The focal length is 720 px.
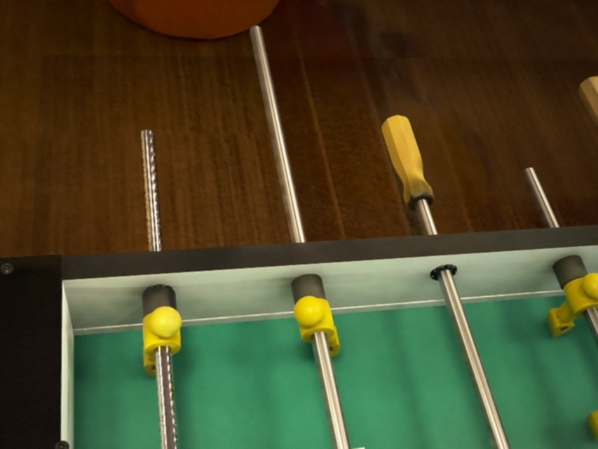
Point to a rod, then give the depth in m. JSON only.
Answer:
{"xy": [317, 327], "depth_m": 0.690}

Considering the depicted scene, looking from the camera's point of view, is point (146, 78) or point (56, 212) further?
point (146, 78)

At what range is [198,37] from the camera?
81.47 inches

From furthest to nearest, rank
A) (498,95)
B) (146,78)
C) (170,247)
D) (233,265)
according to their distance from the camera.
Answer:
(498,95) > (146,78) > (170,247) > (233,265)

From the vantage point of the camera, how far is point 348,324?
801 millimetres

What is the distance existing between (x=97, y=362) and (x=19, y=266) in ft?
0.454

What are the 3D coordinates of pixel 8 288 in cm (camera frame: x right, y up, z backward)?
(-25.6, -5.6, -63.5)

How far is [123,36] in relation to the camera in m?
2.059

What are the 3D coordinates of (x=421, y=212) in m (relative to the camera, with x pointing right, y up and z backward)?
(0.136, 0.013, -0.805)

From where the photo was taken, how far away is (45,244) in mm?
1637

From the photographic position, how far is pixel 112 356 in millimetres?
737

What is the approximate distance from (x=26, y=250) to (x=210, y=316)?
3.291 feet

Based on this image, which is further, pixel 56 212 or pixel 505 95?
pixel 505 95

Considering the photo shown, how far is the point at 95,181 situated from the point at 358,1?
1.076m

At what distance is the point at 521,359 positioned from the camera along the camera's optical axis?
81.1 cm

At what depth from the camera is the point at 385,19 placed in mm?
2288

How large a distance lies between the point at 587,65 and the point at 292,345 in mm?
1903

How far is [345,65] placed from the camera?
84.06 inches
